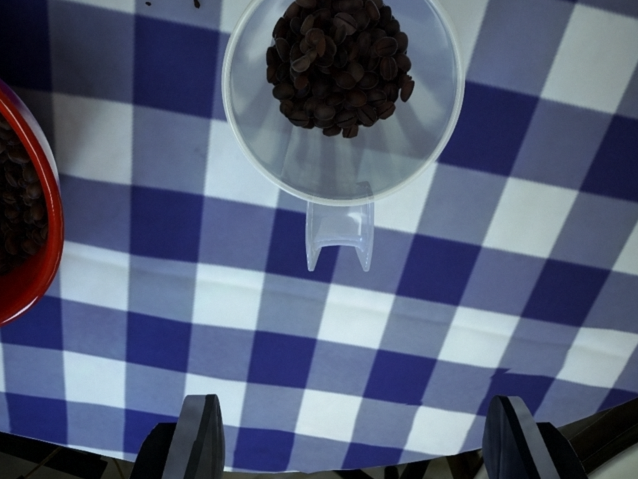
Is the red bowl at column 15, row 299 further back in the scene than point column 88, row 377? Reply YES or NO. NO
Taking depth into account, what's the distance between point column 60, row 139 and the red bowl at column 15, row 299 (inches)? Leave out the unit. 3.4
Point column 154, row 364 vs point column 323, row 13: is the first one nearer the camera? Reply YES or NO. NO
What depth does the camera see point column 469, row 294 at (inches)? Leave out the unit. 12.4
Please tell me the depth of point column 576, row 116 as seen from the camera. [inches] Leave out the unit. 10.4
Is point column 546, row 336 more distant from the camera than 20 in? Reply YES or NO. NO
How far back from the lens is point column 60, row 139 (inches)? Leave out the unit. 10.7
